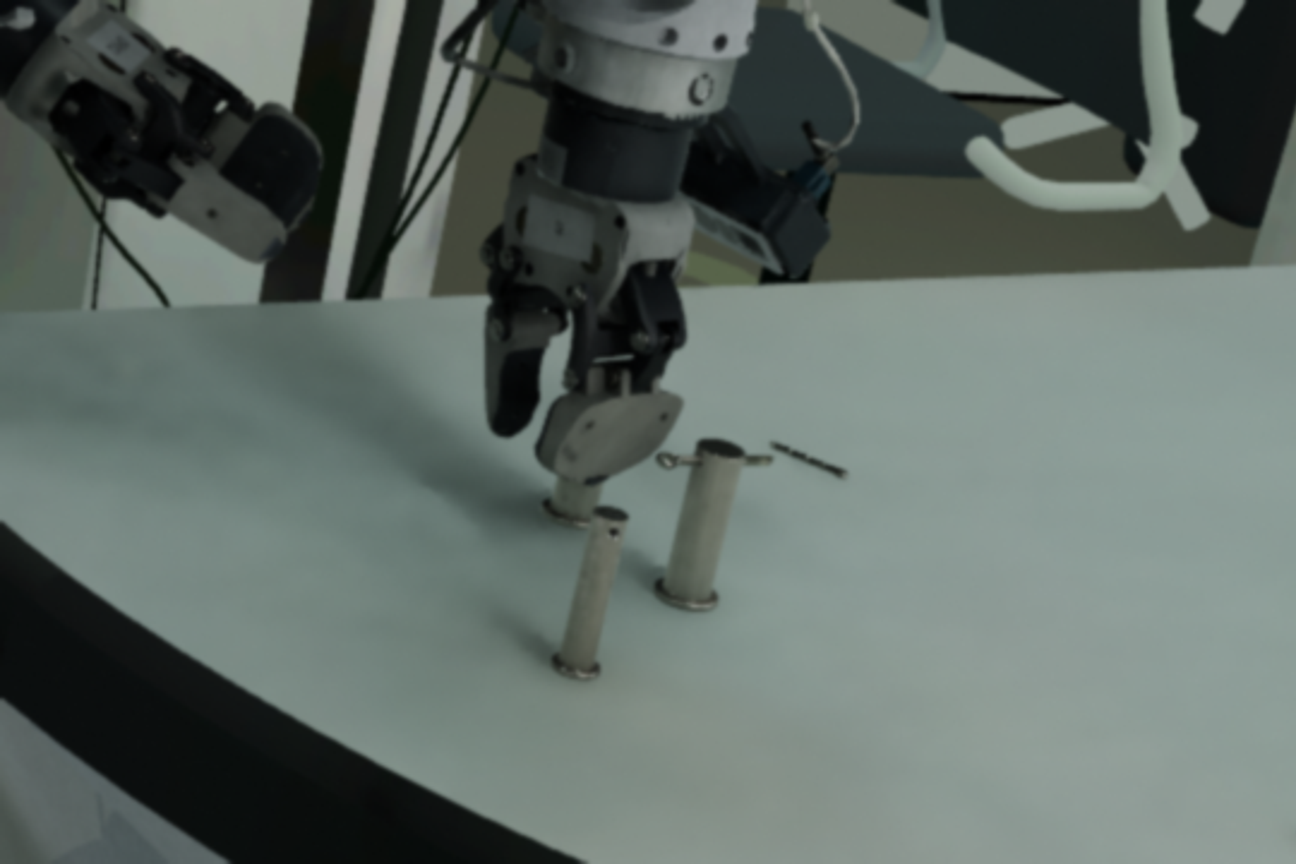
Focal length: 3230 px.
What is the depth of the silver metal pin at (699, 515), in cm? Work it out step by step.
Actual span ≈ 6.8 cm
Edge pixels: (682, 609), (714, 439)
Apparent span = sqrt((714 - 682)^2 + (609 - 439)^2) = 173 px
Distance from the camera = focal length * actual span / apparent span = 3230 * 6.8 / 173 = 127.0 cm
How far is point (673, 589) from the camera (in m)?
1.264
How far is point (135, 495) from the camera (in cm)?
124.2
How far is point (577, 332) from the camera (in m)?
1.245
